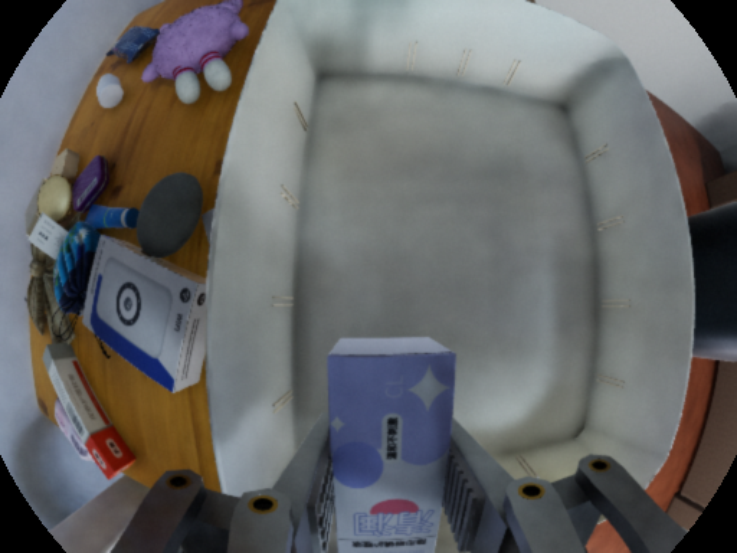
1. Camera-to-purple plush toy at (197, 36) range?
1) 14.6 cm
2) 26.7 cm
1
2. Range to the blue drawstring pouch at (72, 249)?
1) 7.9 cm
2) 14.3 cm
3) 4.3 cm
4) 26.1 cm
2
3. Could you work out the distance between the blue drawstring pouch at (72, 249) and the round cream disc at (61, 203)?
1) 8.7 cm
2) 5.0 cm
1
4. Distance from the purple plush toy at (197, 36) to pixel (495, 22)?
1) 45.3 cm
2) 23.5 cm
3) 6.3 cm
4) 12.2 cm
2
